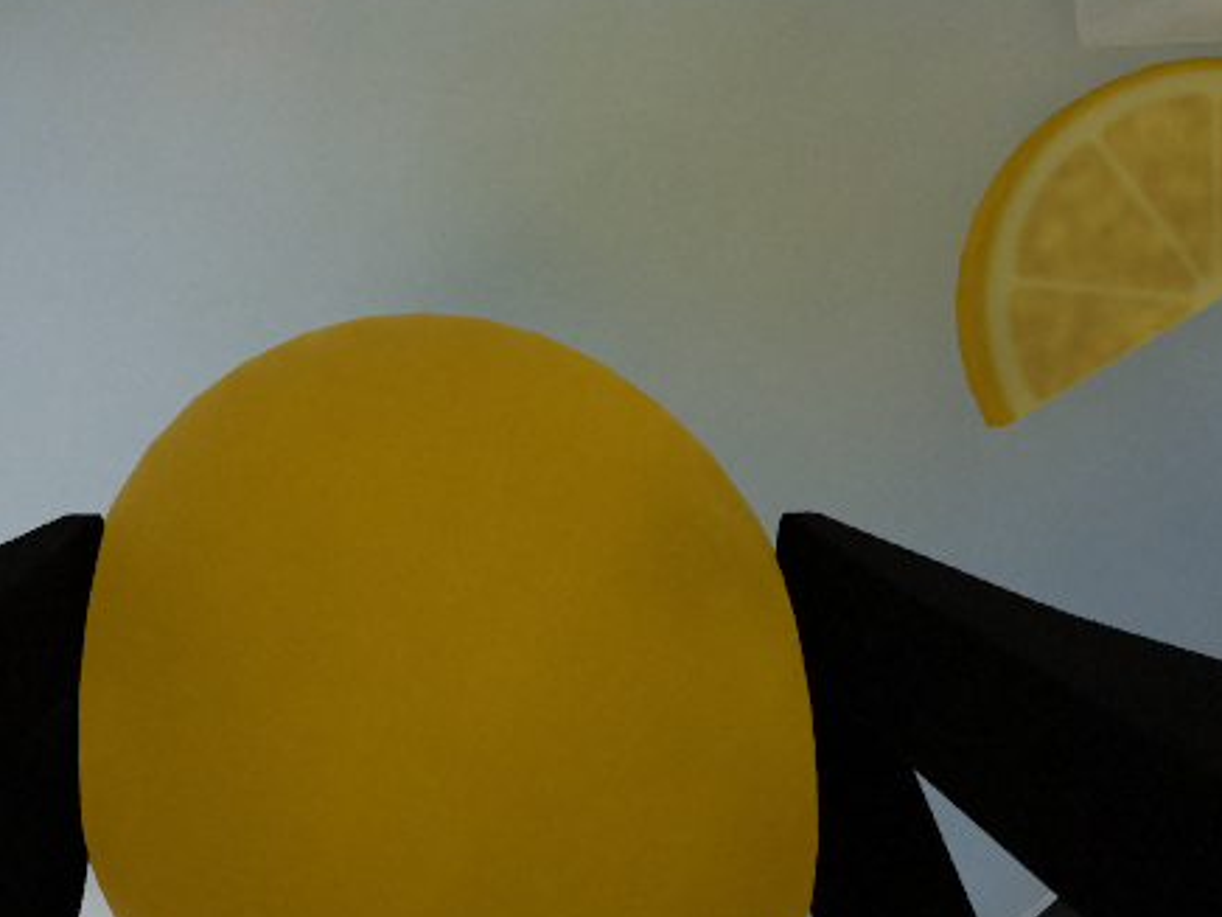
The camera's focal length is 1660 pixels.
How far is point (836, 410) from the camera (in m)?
0.186
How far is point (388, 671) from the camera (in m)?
0.096
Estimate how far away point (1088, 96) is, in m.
0.181
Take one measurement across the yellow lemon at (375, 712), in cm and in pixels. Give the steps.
True size: about 4.7 cm
Opposite edges: (79, 712), (809, 712)
Apparent size = 809 - 79 = 730 px
